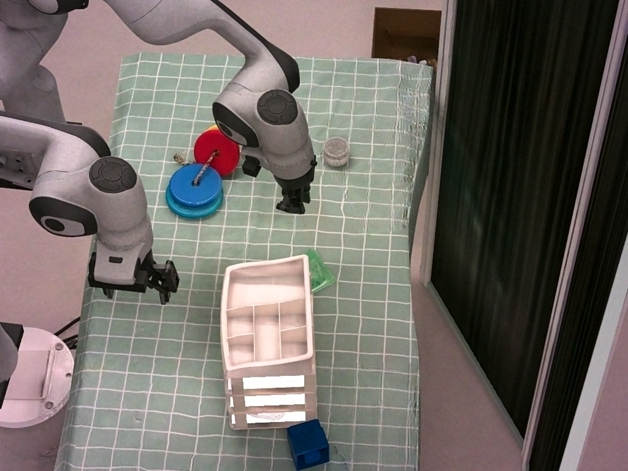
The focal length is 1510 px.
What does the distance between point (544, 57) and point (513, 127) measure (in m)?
0.269

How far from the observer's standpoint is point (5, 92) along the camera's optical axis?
2778 mm

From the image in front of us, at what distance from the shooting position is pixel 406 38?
4128mm

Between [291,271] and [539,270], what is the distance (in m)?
0.600

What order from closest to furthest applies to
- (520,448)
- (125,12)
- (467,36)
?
(125,12)
(467,36)
(520,448)

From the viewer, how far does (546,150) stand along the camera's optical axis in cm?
281.3

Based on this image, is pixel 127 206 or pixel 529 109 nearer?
pixel 127 206

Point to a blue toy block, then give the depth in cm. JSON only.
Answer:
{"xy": [302, 446], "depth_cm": 266.3}

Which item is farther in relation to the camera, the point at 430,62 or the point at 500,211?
the point at 430,62

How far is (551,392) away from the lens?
10.015 ft

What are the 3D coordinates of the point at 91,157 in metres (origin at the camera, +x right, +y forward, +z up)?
(-0.347, 2.349, 0.122)

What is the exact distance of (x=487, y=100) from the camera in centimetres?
300.1

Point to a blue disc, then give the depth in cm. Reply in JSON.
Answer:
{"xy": [180, 177], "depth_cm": 305.5}

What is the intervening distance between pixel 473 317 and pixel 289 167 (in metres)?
1.022

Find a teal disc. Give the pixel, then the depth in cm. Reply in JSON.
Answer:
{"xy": [191, 214], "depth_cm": 301.9}

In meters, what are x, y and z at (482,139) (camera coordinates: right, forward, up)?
(0.346, 3.100, 0.197)

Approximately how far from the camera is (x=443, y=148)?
3344 millimetres

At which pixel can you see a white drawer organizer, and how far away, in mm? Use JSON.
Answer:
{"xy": [271, 362], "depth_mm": 2571}

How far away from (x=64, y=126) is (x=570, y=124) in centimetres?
90.0

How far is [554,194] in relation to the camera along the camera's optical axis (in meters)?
2.846

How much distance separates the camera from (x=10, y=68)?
276.3 cm
